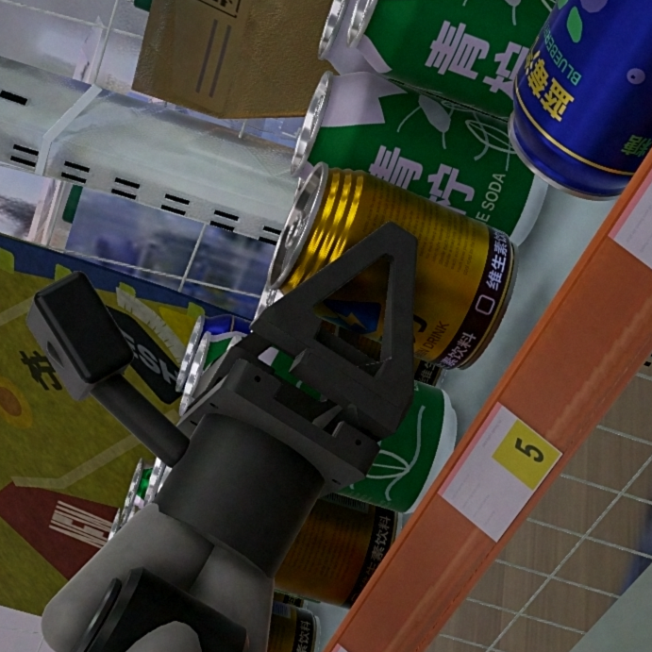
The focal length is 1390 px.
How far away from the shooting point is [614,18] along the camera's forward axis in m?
0.455

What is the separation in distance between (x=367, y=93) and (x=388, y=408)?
182 mm

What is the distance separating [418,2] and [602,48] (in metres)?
0.135

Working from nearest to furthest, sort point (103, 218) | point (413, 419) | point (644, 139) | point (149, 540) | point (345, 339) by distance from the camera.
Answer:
point (644, 139), point (149, 540), point (345, 339), point (413, 419), point (103, 218)

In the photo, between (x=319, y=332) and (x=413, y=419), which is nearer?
(x=319, y=332)

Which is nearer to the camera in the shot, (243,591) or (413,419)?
(243,591)

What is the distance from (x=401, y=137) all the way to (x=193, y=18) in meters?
0.223

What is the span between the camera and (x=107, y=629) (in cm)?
47.5

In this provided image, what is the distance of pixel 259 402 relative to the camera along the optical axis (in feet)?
1.689

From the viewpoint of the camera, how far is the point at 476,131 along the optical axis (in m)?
0.651

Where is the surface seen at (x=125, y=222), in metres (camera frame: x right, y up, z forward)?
(-0.144, 0.074, 0.994)

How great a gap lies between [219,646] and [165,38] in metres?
0.442

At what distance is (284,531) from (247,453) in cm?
3.4

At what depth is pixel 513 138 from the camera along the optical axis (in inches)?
20.31

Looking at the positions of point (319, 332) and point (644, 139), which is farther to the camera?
point (319, 332)

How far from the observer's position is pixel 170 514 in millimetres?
529

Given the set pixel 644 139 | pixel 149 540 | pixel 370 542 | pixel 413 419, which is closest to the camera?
pixel 644 139

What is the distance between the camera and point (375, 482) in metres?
0.667

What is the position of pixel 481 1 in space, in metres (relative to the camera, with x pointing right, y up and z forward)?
(0.066, 0.137, 0.583)

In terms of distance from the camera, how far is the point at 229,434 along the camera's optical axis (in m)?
0.539

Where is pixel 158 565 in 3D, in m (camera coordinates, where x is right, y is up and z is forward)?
(-0.062, -0.088, 0.514)

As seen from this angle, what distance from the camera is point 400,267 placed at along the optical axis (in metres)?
0.557

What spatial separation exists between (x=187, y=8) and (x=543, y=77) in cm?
36.6
